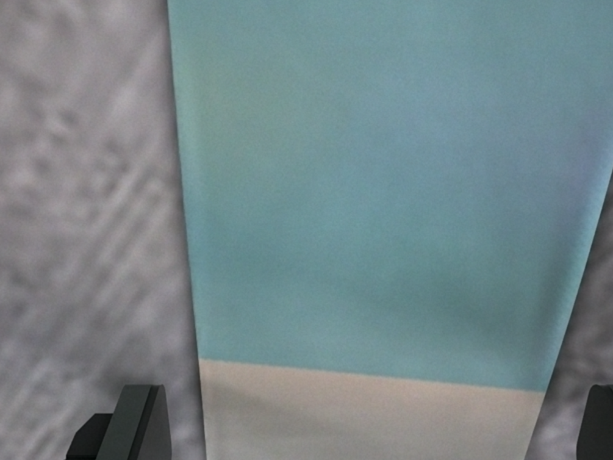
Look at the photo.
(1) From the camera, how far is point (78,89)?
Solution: 0.10 meters
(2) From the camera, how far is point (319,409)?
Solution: 0.14 meters
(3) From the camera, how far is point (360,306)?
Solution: 0.12 meters
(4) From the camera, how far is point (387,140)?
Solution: 0.10 meters
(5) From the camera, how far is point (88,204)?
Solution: 0.11 meters
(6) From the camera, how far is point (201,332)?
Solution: 0.12 meters
